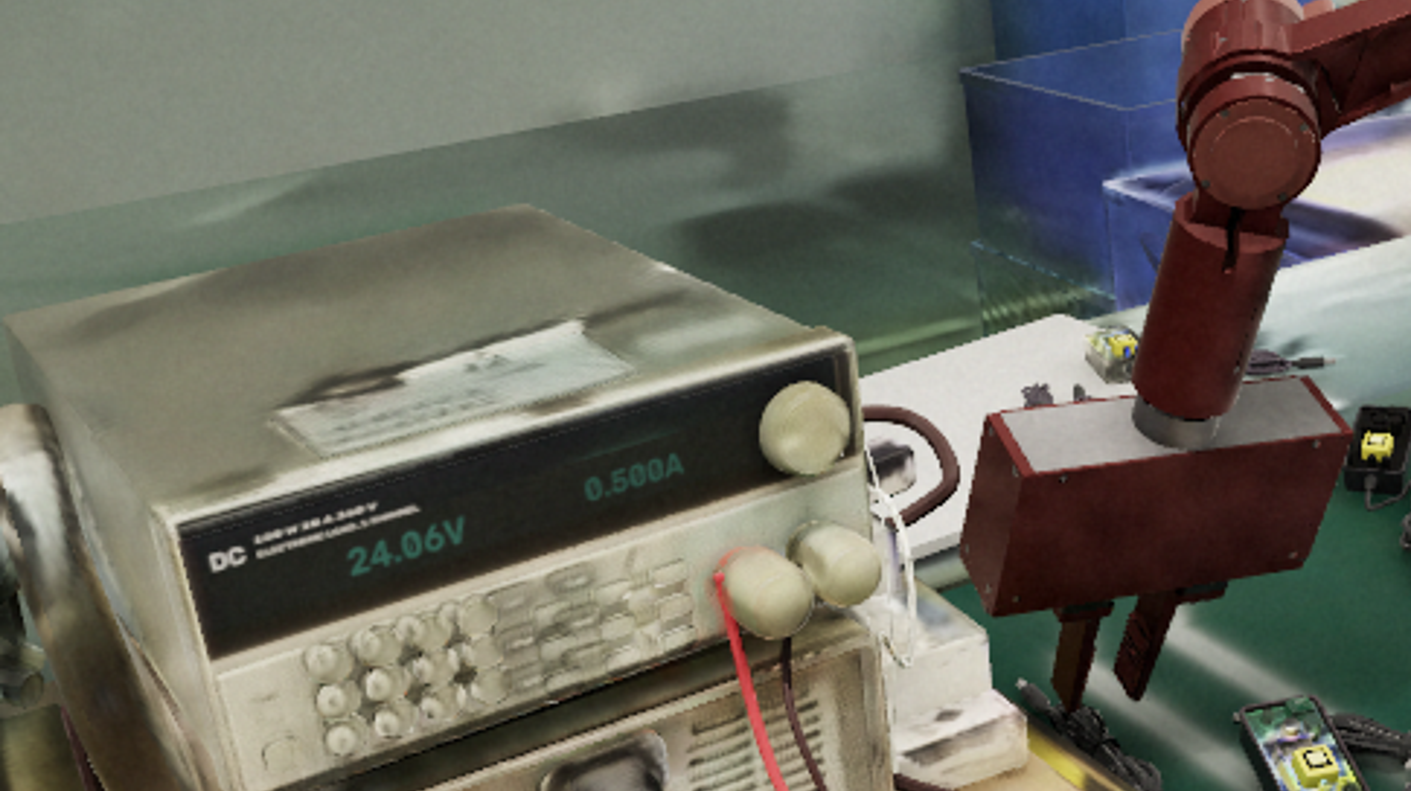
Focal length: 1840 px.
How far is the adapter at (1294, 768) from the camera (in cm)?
88.0
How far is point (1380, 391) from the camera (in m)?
1.379
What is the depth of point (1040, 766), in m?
0.780
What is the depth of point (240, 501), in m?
0.524
